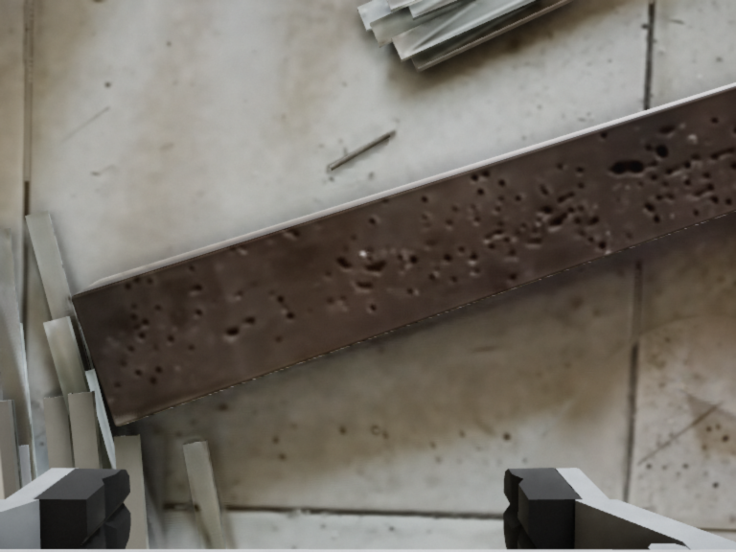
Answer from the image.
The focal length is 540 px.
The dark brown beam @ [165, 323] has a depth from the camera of 24 cm.
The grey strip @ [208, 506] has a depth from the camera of 27 cm.
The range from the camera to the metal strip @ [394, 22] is 26 cm.
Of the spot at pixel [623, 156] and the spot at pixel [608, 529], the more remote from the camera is the spot at pixel [623, 156].
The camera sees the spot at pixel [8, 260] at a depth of 27 cm.
